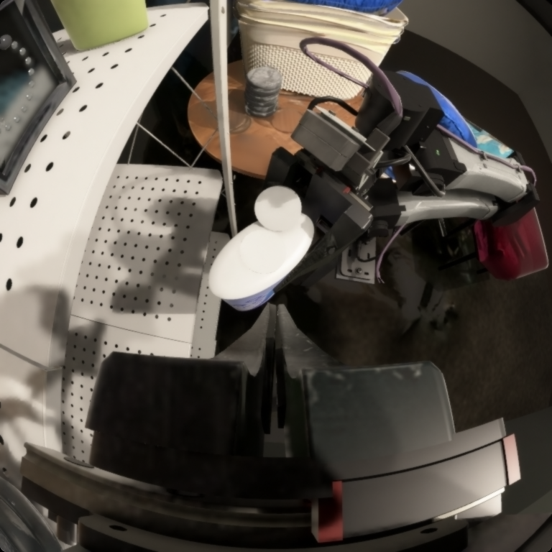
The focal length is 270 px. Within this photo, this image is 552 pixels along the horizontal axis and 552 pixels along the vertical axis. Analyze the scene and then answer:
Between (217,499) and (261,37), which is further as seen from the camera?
(261,37)

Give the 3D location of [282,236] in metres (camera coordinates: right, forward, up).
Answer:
(0.005, 0.224, 0.034)

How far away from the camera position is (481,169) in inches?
10.00

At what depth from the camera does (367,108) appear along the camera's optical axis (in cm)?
19.5

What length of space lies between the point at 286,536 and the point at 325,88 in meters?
0.766

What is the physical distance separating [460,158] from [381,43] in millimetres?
418

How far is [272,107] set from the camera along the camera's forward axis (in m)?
0.555

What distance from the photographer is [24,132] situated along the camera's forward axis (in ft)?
0.367

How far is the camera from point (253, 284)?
214 mm

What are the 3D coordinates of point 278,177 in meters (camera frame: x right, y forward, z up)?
(0.002, 0.219, 0.084)

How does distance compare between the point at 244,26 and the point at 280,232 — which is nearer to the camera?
the point at 280,232

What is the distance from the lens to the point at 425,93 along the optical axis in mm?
175

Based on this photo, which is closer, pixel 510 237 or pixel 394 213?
pixel 394 213

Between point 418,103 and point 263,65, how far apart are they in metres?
0.527

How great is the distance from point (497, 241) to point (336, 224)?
0.866 meters

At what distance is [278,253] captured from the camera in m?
0.220

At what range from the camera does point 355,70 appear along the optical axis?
49.7cm
